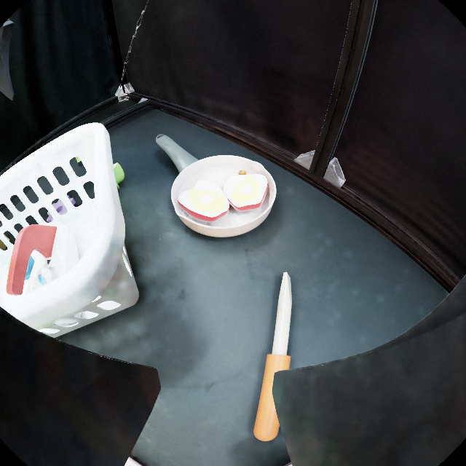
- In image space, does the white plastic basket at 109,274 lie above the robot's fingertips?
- Yes.
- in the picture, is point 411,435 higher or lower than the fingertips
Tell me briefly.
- Point 411,435 is lower in the picture.
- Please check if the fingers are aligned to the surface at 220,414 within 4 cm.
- no
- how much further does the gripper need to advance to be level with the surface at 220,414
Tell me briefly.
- About 5.9 cm.
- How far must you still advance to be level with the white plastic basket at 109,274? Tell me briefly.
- 3.0 cm.
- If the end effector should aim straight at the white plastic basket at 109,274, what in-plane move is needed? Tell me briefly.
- 5.7 cm to the left and 3.4 cm up, roughly.
